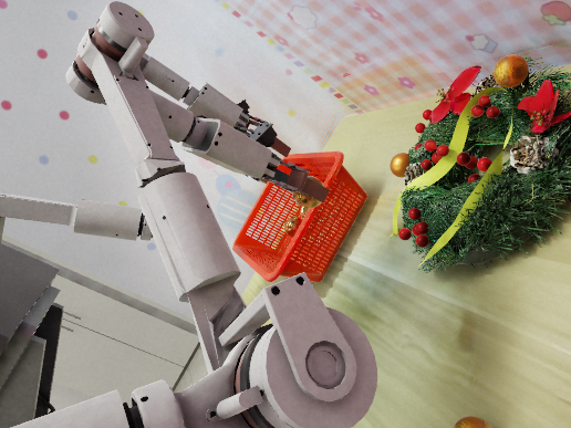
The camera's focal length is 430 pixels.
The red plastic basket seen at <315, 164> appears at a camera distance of 0.922 m.
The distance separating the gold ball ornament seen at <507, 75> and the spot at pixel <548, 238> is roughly 0.196 m.
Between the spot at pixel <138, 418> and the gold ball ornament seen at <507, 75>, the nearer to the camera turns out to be the spot at pixel <138, 418>.
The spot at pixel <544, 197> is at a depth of 0.443 m.
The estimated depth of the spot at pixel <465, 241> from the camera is 0.496 m.
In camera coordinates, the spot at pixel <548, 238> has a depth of 0.457 m.
